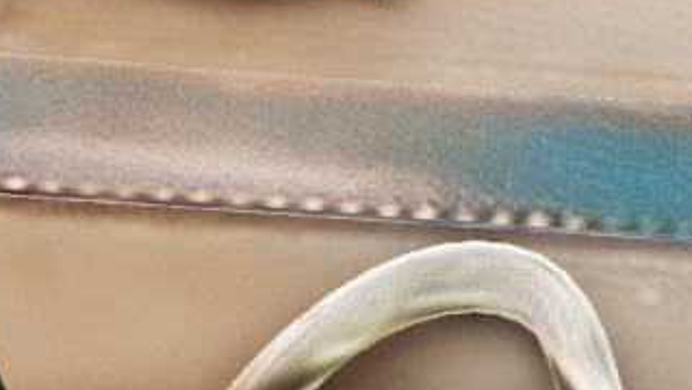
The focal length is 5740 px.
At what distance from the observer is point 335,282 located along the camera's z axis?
2.856ft

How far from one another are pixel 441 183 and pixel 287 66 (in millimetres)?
34

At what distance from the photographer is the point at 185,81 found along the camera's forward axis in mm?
889

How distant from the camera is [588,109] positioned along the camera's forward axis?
0.890m

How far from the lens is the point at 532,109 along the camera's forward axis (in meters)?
0.889

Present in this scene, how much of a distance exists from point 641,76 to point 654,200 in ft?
0.087

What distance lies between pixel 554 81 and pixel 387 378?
0.063 m

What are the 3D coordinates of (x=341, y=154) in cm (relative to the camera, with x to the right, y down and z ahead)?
(-0.1, -0.6, 88.2)

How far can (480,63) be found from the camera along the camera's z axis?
35.34 inches

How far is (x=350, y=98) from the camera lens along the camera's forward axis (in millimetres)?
889

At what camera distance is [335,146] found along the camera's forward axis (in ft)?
2.896

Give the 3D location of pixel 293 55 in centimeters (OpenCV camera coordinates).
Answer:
(-0.8, -2.2, 89.7)

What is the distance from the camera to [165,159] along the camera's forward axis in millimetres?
880

